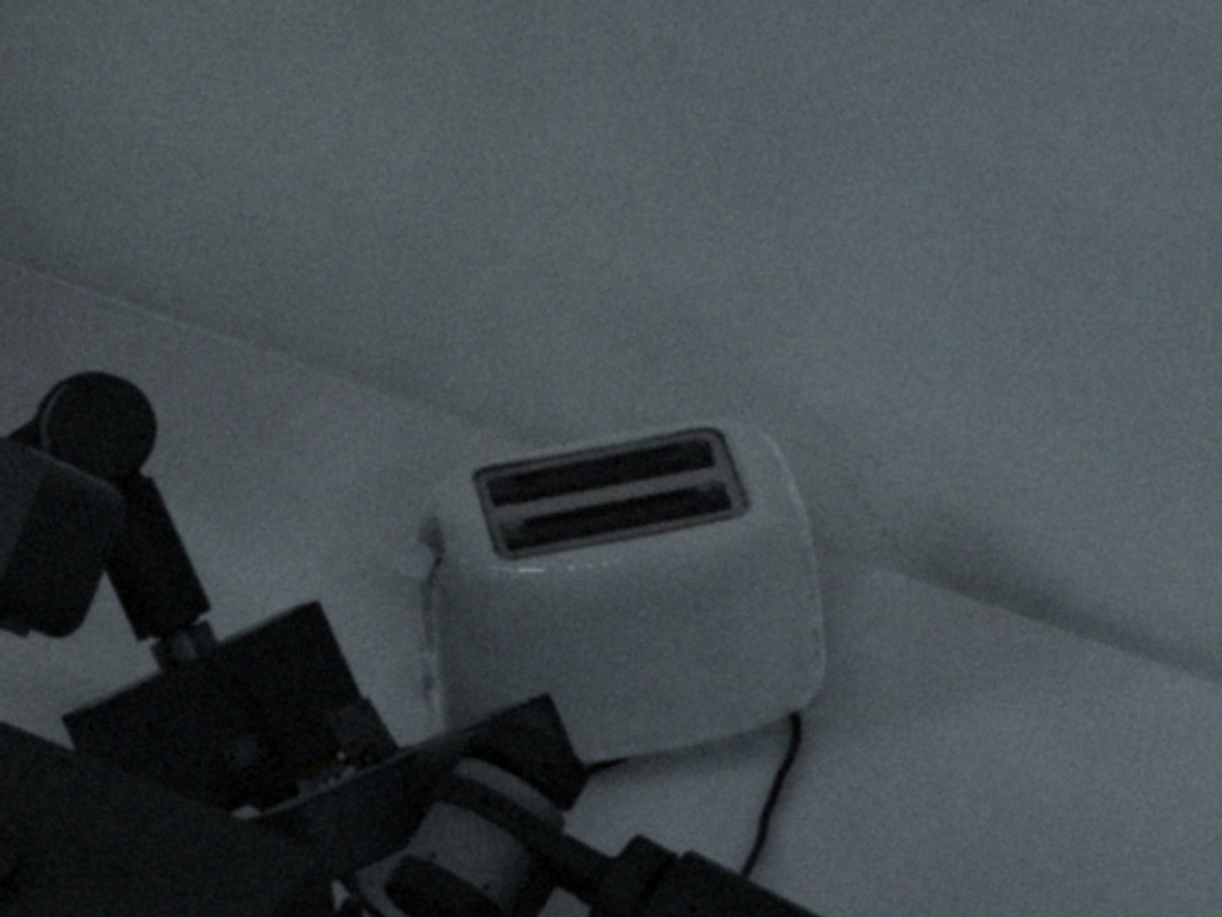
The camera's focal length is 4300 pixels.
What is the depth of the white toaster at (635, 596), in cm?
263.3
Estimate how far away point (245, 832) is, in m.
1.856
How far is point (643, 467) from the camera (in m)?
2.590
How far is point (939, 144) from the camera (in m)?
2.499
